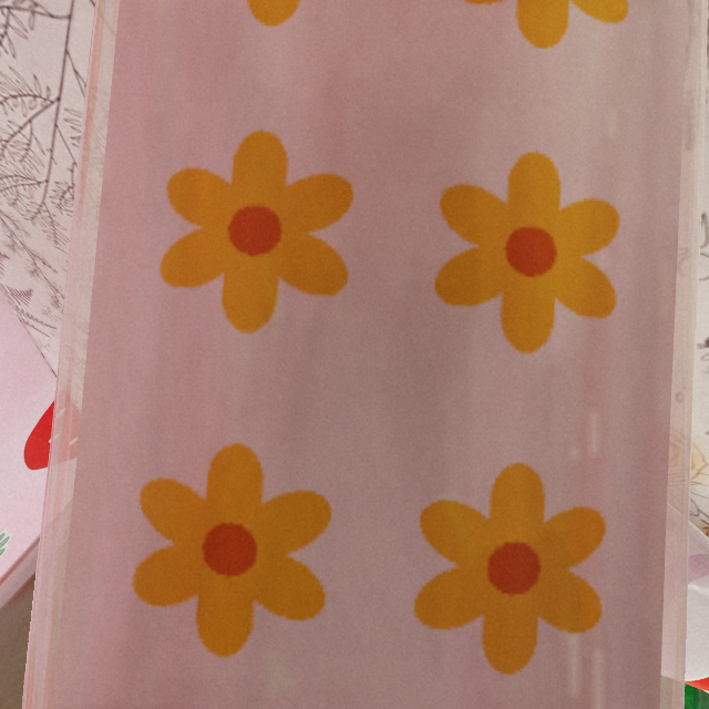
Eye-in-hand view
The 3D distance between the spot at [700, 290] and the spot at [213, 466] comes to 0.139m.
Behind the spot at [700, 290], at a greater camera distance, sits the spot at [19, 363], by 0.391m.
The segment joining the spot at [222, 176] and the spot at [628, 368] has a length of 0.033m.
Between the spot at [19, 363] and the spot at [465, 308], the distance is 0.575m.
Relative to the camera, the spot at [213, 466] sits at a depth of 0.044m.
